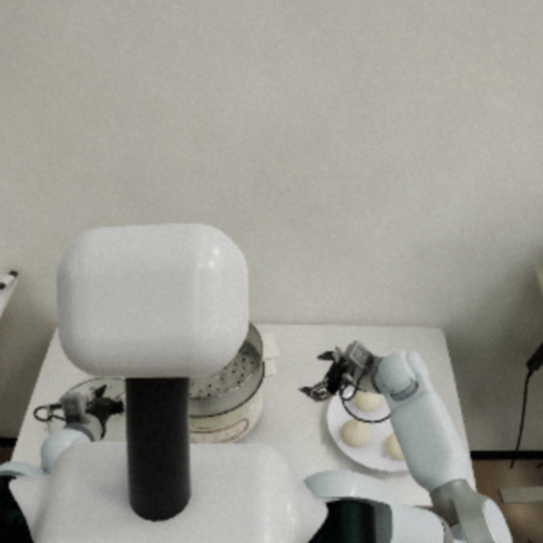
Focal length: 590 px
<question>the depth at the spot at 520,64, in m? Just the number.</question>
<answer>1.19</answer>
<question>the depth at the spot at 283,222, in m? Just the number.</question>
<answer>1.51</answer>
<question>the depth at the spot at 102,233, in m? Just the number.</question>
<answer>0.44</answer>
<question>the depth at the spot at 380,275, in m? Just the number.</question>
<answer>1.61</answer>
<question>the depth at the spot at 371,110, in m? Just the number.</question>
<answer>1.30</answer>
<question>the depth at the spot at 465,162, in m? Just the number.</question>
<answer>1.37</answer>
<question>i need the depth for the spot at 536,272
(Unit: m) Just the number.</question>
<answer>1.52</answer>
